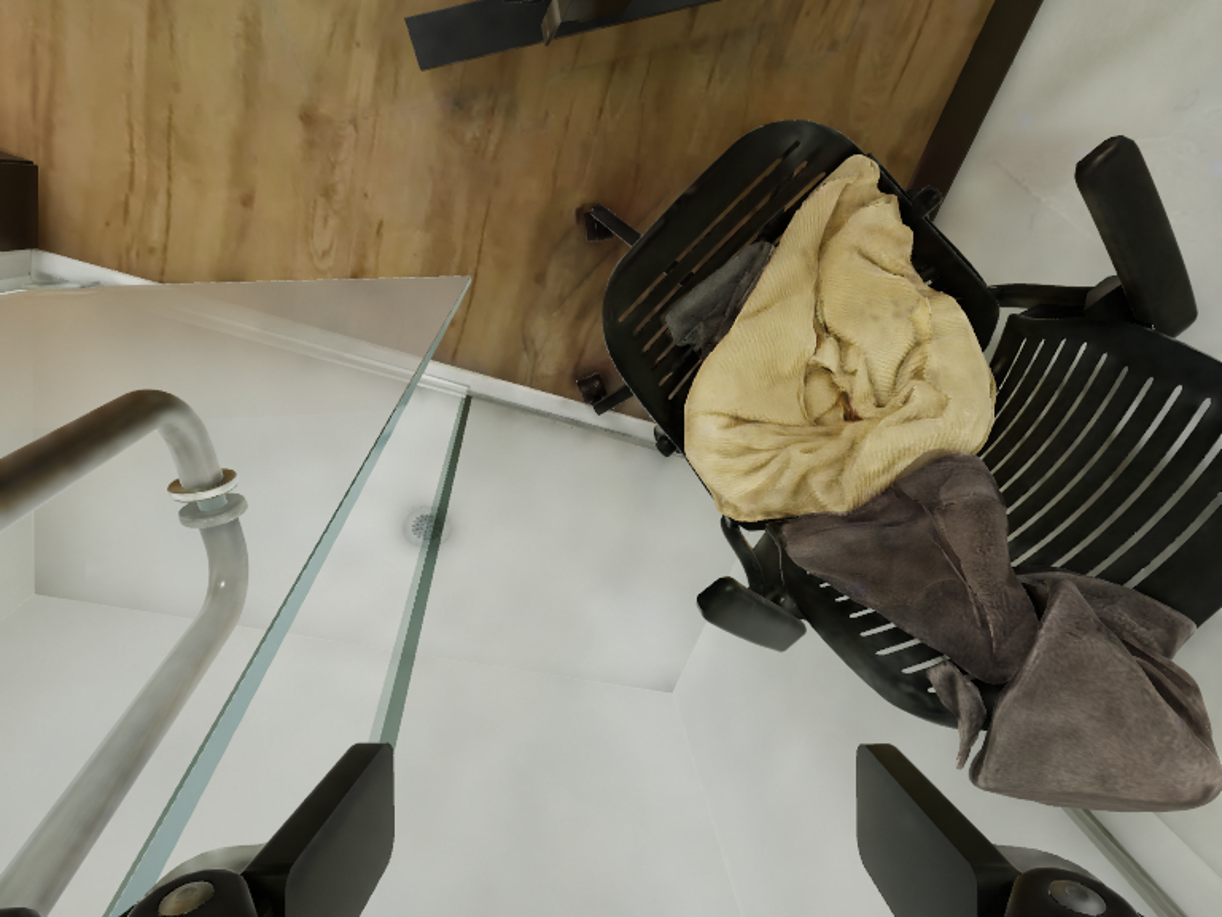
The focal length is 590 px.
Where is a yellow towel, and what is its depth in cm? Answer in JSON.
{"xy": [853, 335], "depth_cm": 75.4}
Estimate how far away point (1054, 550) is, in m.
0.63
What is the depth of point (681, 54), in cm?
107.7
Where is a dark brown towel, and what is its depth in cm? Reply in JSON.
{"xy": [1124, 707], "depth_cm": 45.4}
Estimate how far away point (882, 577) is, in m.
0.68
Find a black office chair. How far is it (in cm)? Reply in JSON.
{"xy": [1114, 188], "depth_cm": 54.1}
